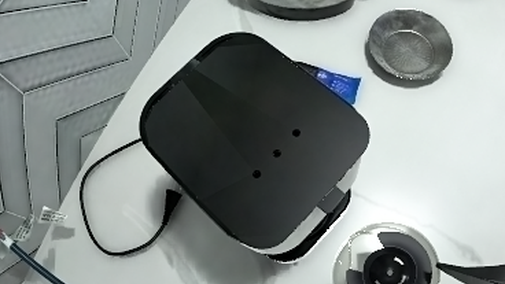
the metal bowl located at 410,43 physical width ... 0.133 m
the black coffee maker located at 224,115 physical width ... 0.137 m
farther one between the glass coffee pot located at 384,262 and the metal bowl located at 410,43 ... the metal bowl
